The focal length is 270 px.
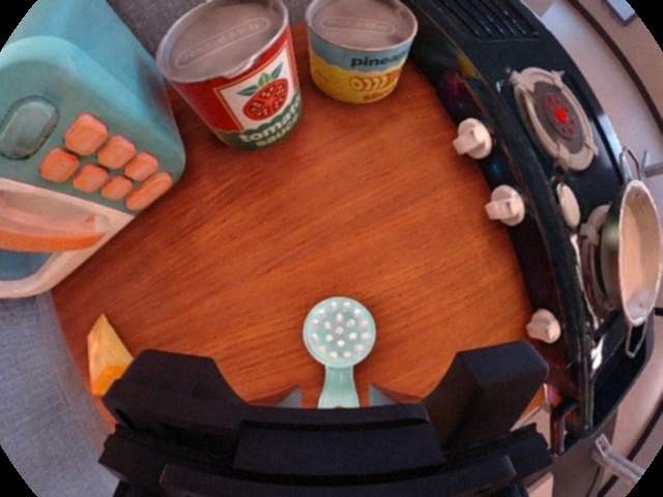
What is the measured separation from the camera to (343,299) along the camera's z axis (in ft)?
0.505

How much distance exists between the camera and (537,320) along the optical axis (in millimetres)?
144

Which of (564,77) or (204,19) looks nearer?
(204,19)

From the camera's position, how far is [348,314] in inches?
5.88

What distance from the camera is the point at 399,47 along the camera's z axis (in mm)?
111

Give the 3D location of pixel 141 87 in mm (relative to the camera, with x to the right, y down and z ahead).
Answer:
(-97, -82, 93)

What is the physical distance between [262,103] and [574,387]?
0.283m

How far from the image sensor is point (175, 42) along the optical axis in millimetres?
91

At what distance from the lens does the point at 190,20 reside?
0.291 feet

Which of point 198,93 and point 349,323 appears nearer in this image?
point 198,93

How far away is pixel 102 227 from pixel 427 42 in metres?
0.248

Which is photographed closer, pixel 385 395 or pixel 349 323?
pixel 385 395

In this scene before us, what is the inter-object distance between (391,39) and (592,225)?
0.580 feet

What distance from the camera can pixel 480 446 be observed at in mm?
31

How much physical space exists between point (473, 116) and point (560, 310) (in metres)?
0.138

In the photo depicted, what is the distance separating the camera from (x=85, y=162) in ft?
0.273

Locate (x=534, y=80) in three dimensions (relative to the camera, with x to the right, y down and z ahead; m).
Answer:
(0.143, -0.119, 0.122)
